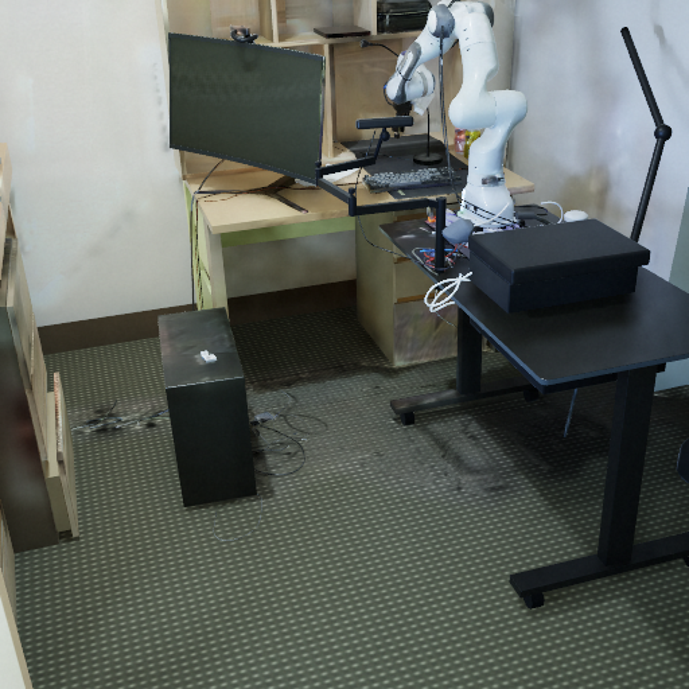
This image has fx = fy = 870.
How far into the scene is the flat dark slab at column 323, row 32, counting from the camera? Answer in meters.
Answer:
3.40
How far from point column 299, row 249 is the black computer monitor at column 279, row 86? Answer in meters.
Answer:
1.18
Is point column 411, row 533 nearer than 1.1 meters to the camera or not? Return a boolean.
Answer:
False
